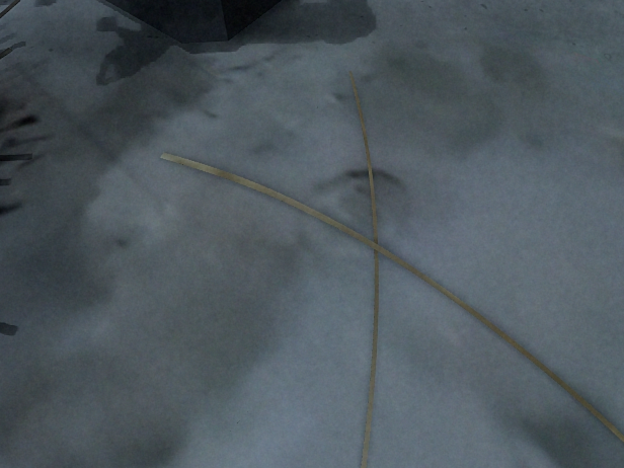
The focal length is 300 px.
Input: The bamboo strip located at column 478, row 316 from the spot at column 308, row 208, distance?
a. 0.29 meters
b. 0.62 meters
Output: a
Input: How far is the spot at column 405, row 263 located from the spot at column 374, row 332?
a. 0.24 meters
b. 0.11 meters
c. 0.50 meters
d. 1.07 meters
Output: b
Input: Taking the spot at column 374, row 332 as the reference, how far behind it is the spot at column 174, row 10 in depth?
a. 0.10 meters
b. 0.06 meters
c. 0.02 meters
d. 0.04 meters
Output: a
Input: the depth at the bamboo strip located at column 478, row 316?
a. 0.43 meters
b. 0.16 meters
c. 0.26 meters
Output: a
